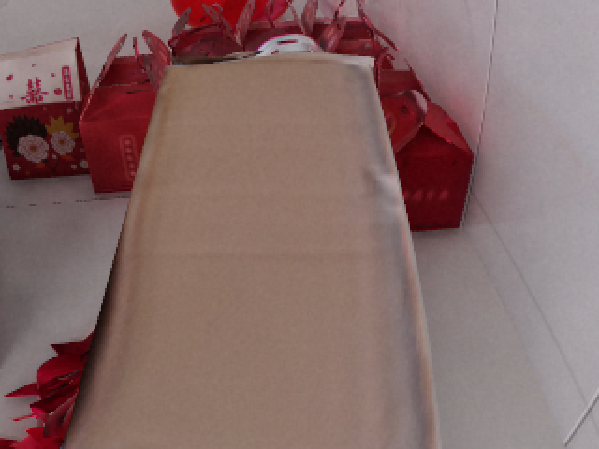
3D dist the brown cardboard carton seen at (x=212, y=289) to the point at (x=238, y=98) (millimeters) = 152
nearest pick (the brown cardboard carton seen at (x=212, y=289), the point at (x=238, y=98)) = brown cardboard carton seen at (x=212, y=289)
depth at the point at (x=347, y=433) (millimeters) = 165
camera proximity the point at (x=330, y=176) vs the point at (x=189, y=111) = point at (x=330, y=176)
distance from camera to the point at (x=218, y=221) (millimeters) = 240
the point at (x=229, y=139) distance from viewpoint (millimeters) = 291
